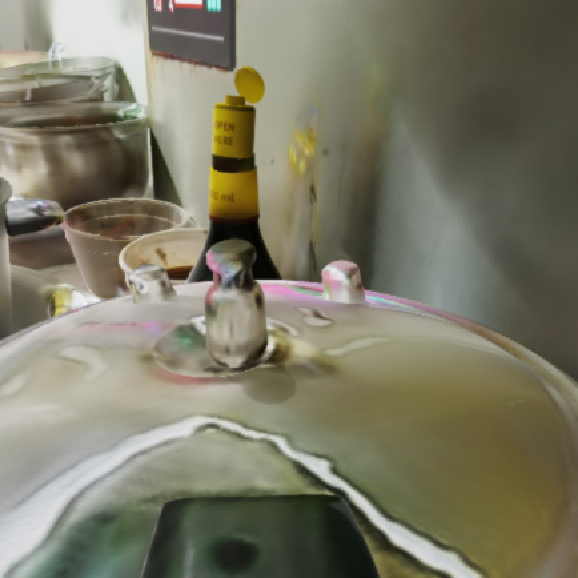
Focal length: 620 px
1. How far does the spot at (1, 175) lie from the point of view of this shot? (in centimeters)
Depth: 90.5 centimeters.
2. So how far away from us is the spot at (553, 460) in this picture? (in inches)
Looks like 7.7 inches.
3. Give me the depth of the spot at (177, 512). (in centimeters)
Maybe 14.6 centimeters.
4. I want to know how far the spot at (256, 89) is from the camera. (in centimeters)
Maybe 44.5 centimeters.
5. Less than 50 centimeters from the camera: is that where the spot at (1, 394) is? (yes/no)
Yes.
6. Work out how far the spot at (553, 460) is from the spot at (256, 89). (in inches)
roughly 13.1 inches
